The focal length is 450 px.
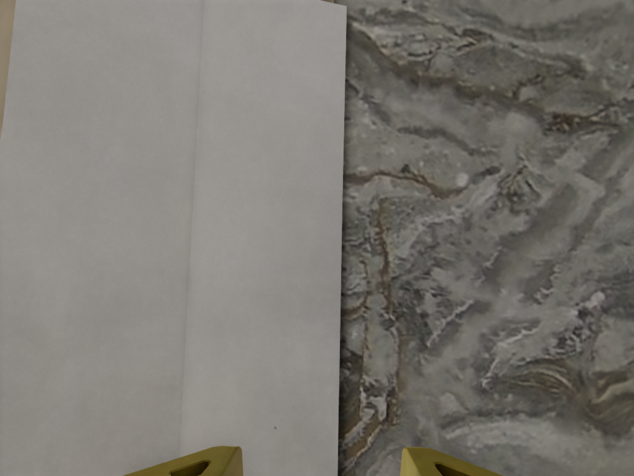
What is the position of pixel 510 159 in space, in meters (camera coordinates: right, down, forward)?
(0.072, -0.029, 0.166)

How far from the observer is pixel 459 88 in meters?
0.170

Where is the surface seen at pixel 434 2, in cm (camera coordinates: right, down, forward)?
(4.6, -9.2, 17.5)

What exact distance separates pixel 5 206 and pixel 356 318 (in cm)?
11.2

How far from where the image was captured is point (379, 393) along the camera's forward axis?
0.157m

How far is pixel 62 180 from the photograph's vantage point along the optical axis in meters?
0.127

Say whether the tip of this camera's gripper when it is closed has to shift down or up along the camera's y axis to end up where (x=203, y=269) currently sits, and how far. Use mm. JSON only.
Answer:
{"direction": "up", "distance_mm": 36}

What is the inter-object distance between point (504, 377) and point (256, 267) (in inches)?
3.74

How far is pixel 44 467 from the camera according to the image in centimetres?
11.7

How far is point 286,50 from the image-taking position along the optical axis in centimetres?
16.4

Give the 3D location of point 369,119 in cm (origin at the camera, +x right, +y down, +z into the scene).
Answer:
(2.0, -4.5, 16.9)

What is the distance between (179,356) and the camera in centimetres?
14.0

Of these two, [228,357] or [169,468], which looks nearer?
[169,468]

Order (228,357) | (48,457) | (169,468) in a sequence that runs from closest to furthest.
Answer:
(169,468) → (48,457) → (228,357)

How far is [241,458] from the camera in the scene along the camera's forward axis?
0.287 feet

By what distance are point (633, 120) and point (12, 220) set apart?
0.685 feet

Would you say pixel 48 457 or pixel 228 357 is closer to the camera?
pixel 48 457

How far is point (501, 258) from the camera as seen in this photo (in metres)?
0.162

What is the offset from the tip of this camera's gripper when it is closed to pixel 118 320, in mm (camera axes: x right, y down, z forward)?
(-60, -22, 41)

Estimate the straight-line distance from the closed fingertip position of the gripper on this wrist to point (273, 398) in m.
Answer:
0.060

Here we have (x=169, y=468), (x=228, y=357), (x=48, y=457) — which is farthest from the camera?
(x=228, y=357)

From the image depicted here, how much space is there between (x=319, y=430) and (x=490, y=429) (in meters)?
0.060

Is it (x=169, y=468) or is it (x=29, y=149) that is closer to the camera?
(x=169, y=468)

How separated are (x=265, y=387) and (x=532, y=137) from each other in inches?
5.19

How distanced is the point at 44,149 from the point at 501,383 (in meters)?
0.163

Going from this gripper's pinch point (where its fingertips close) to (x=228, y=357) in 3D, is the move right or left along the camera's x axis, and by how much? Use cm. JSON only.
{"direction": "left", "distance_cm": 3.0}

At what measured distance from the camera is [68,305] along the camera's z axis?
12.4cm
